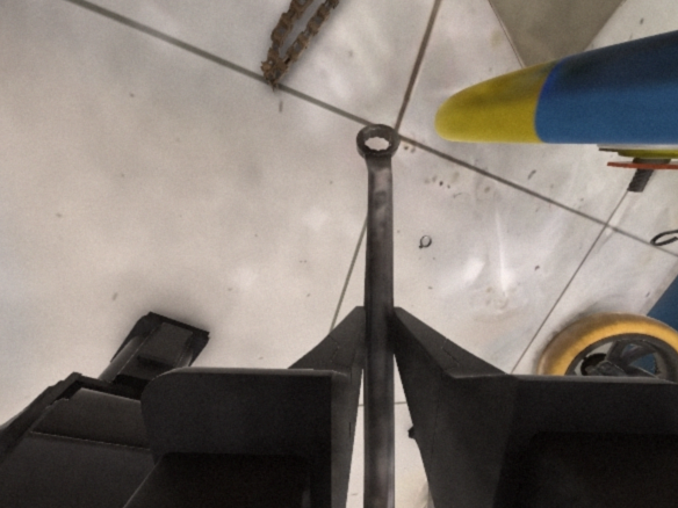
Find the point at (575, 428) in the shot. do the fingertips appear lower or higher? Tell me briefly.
In the shot, the fingertips appear higher than the point at (575, 428).
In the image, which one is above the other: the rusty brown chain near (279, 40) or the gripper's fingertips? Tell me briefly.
In the image, the rusty brown chain near (279, 40) is above the gripper's fingertips.
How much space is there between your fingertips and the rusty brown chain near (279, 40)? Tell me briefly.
Approximately 8.4 inches.
